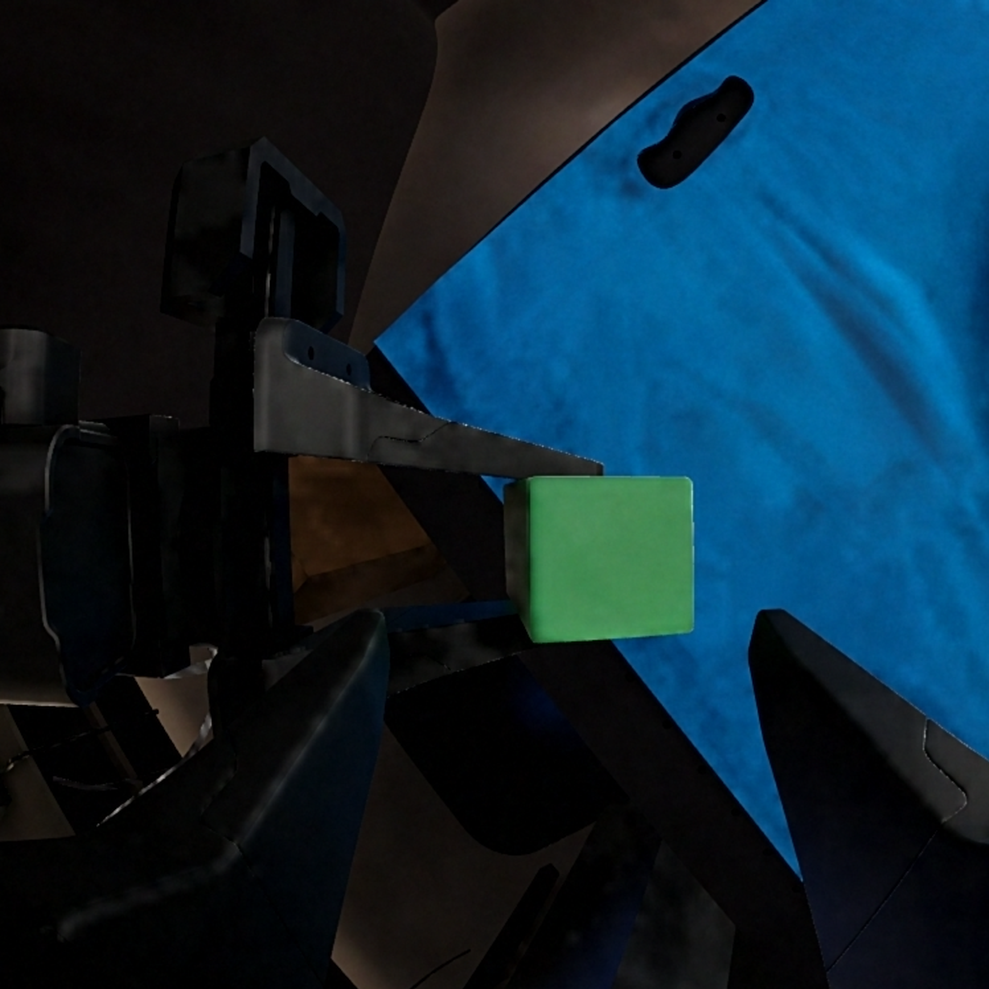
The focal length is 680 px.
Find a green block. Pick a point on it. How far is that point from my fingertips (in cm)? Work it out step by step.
Where the fingertips would meet: pixel (572, 639), depth ≈ 10.6 cm
Green block: pixel (630, 536), depth ≈ 11.4 cm
Ahead = object depth - fingertip depth = 11.4 - 10.6 = 0.8 cm
Right of the fingertips ≈ 1.0 cm
Down from the fingertips ≈ -1.6 cm
Distance = sqrt(ahead^2 + right^2 + down^2) = sqrt(0.8^2 + 1.0^2 + (-1.6)^2) = 2.0 cm
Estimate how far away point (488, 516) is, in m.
0.337
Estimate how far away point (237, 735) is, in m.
0.070
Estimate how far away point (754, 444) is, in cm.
28.9
